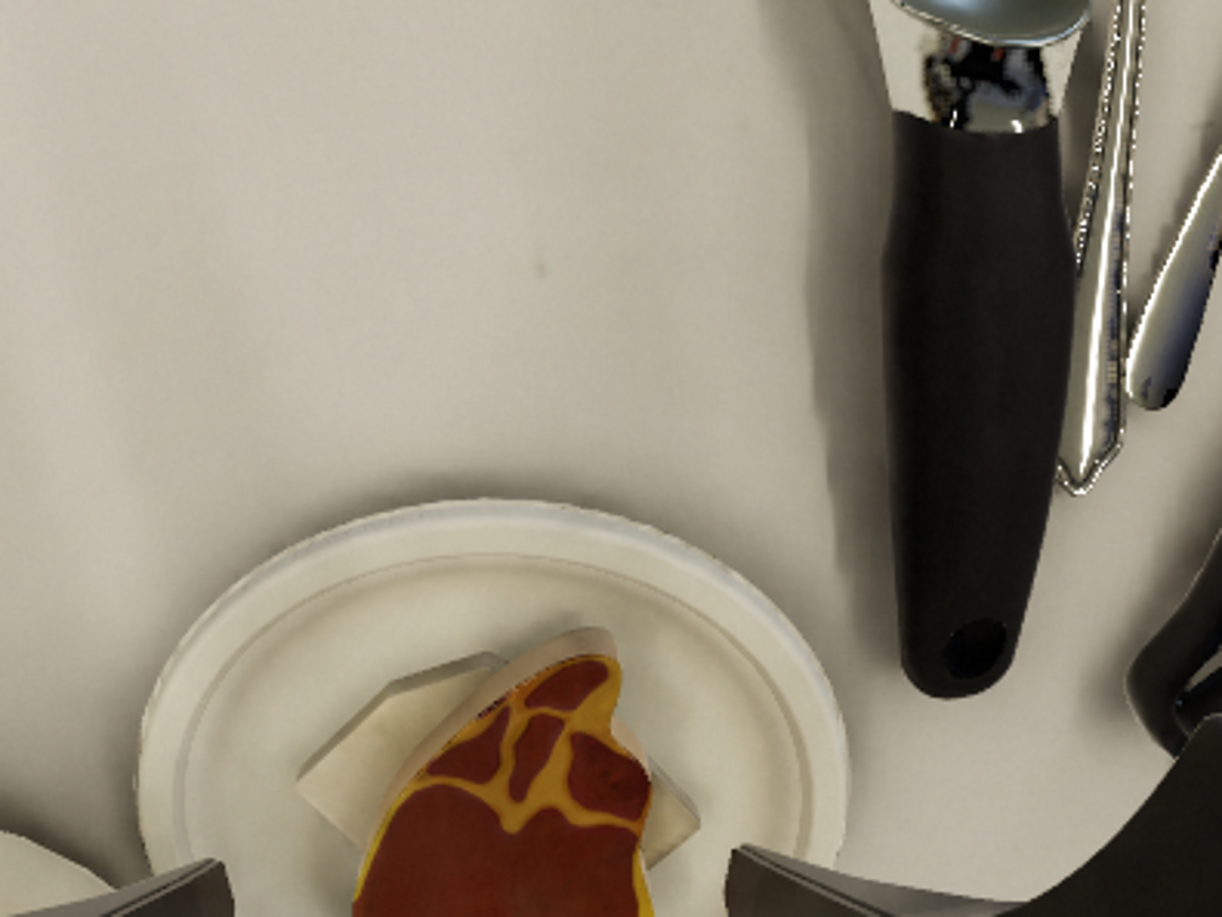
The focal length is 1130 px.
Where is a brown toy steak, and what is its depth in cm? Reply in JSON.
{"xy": [467, 872], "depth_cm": 21.5}
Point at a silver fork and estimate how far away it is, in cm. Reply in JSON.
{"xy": [1097, 427], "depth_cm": 20.1}
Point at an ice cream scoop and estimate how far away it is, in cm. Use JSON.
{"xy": [998, 294], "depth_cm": 17.0}
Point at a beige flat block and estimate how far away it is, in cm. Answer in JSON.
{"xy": [340, 782], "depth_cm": 22.1}
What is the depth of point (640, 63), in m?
0.188
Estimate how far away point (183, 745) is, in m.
0.212
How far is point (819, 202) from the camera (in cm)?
19.4
